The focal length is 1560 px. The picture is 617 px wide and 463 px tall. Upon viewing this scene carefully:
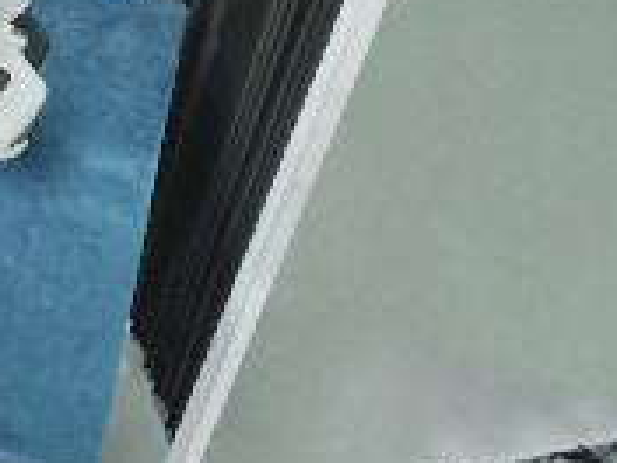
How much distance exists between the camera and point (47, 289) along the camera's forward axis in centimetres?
129.2

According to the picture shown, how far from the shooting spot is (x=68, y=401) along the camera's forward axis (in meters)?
1.22

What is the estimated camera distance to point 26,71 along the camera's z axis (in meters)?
0.97

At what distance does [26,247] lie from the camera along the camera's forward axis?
1.31 m

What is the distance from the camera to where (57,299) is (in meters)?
1.29

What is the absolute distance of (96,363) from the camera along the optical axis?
1257 mm
